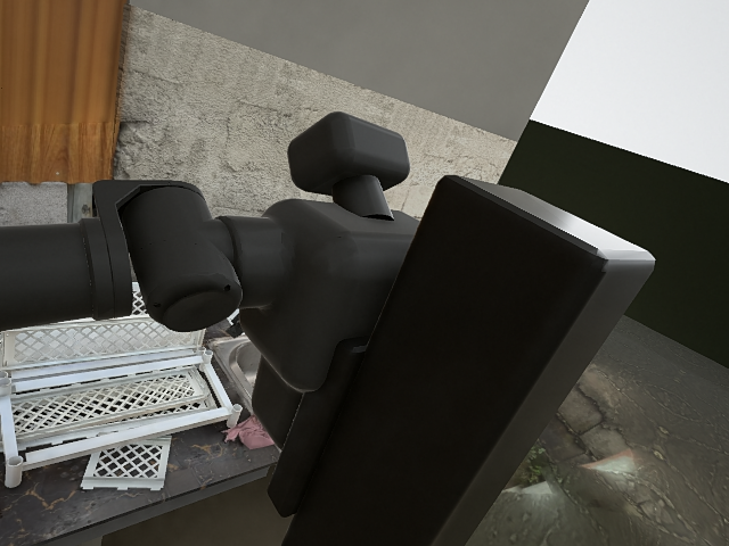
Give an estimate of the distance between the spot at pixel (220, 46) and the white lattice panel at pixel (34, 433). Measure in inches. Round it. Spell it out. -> thirty-six inches
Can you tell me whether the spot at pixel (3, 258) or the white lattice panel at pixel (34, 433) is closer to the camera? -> the spot at pixel (3, 258)
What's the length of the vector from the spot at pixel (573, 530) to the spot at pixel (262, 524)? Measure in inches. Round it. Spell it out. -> fifty-seven inches
